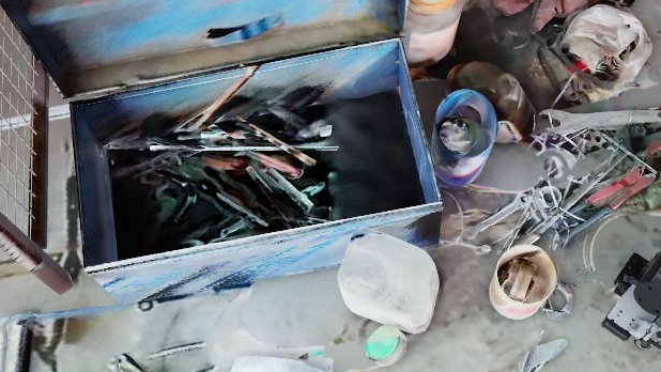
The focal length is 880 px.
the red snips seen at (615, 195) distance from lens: 1.41 meters
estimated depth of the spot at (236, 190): 1.43 meters
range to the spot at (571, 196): 1.43 meters
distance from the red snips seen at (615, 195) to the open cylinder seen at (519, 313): 0.26 meters
